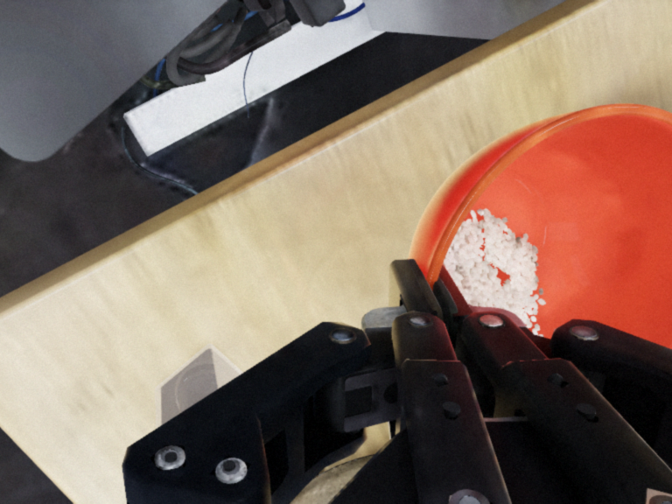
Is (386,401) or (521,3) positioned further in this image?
(521,3)

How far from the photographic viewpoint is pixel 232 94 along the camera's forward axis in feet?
3.114

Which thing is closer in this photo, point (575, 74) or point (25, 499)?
point (575, 74)

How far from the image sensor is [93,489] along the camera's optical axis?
0.277m

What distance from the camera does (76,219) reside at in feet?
3.227

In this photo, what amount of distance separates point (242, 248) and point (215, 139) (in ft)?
2.614

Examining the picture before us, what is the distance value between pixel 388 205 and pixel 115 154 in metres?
0.821

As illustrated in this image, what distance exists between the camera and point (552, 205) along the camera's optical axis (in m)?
0.223

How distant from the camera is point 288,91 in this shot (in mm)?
1009

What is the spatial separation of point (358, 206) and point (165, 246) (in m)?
0.087

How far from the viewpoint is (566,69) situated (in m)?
0.264

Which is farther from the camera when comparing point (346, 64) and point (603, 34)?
point (346, 64)

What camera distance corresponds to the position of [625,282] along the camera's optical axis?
21.8 cm

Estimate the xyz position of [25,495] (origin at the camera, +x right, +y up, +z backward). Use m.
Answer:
(-0.659, -0.518, -1.166)

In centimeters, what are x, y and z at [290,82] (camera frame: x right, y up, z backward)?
(-8.1, 29.9, -100.5)

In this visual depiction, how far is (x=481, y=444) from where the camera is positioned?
0.086m

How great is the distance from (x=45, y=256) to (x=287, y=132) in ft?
1.616

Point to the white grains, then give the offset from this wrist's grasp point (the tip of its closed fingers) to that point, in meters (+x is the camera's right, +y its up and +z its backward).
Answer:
(471, 249), offset (0.024, 0.012, -0.034)
